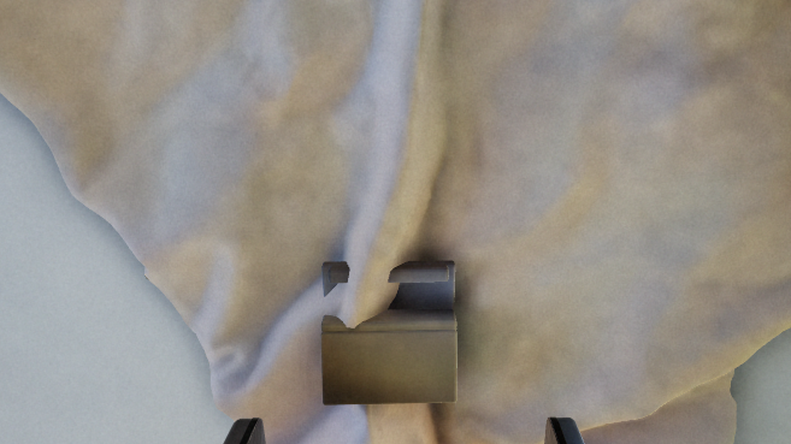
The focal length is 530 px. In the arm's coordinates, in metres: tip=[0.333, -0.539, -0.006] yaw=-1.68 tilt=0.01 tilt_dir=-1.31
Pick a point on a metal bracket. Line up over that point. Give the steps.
Metal bracket: at (417, 372)
Going straight down, the gripper lands at: (406, 370)
Error right in the picture ≈ 0.003 m
Error up in the picture ≈ -0.001 m
Picture right, in the arm's axes = (cos(yaw), sin(yaw)) = (cos(-1.68), sin(-1.68)) = (-0.109, -0.994)
Picture up, in the arm's axes = (-sin(yaw), cos(yaw)) = (0.994, -0.109)
Move = error right * picture right + error up * picture up = 0.003 * (-0.109, -0.994) + (-0.001) * (0.994, -0.109) = (-0.001, -0.003) m
Goal = tip + move = (0.333, -0.539) + (-0.001, -0.003) = (0.332, -0.542) m
Length of the move = sqrt((-0.001)^2 + (-0.003)^2) = 0.003 m
Lined up to begin with (within 0.02 m)? 0.003 < 0.02, so yes
